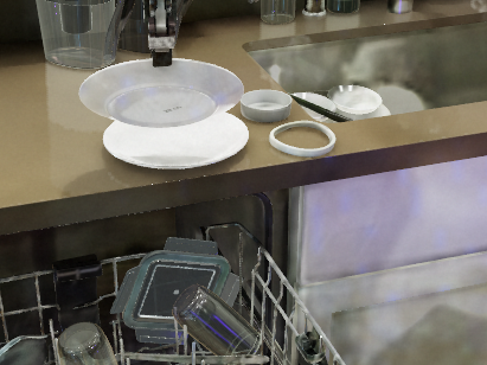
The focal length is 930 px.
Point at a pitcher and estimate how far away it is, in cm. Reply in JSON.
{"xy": [76, 11], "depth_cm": 150.9}
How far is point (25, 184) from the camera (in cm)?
120.6
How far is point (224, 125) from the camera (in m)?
1.320
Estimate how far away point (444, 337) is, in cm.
149.4
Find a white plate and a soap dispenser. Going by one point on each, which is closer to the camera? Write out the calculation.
White plate: pixel (145, 97), depth ≈ 110.3 cm
Soap dispenser: pixel (271, 5), depth ≈ 172.5 cm
Depths: 110.3 < 172.5
Closer to the camera: white plate
